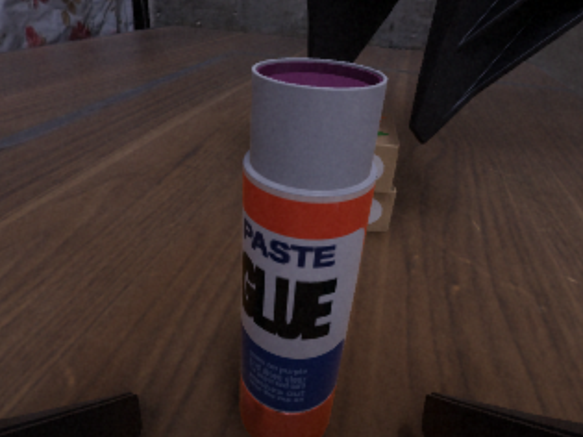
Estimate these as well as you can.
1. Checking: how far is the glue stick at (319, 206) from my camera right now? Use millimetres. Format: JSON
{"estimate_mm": 66}
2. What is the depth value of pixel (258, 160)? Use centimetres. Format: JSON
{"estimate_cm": 6.8}
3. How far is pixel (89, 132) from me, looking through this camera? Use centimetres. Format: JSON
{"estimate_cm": 27.8}
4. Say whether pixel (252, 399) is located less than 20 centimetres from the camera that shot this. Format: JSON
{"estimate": true}
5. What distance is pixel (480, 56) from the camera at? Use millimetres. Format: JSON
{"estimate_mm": 145}
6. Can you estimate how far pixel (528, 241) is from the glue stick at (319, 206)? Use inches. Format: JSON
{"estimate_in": 7.0}
